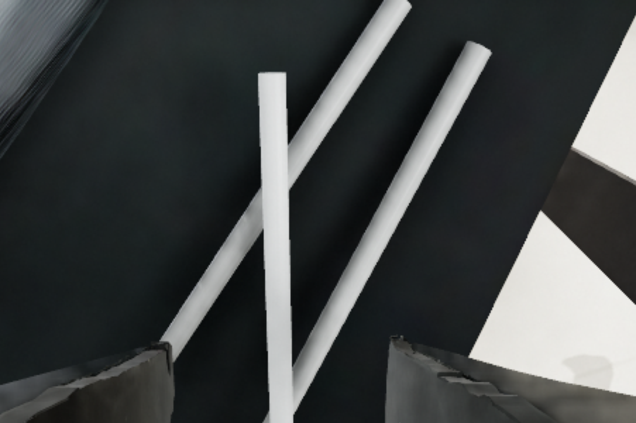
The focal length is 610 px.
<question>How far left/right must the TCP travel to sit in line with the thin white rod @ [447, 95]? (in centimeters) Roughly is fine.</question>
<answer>3 right</answer>
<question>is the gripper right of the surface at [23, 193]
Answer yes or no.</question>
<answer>Yes.</answer>
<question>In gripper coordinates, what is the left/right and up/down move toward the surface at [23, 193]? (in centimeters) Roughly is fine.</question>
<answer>5 left, then 2 up</answer>
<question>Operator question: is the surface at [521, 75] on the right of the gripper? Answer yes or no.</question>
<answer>Yes.</answer>
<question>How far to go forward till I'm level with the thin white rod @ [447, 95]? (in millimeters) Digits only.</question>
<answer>27</answer>
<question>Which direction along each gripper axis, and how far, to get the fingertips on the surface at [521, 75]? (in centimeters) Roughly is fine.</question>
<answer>4 right, then 4 up, then 3 forward</answer>
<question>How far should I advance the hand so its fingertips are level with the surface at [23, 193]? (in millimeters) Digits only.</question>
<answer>41</answer>
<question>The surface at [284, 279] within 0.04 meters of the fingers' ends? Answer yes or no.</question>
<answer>Yes.</answer>
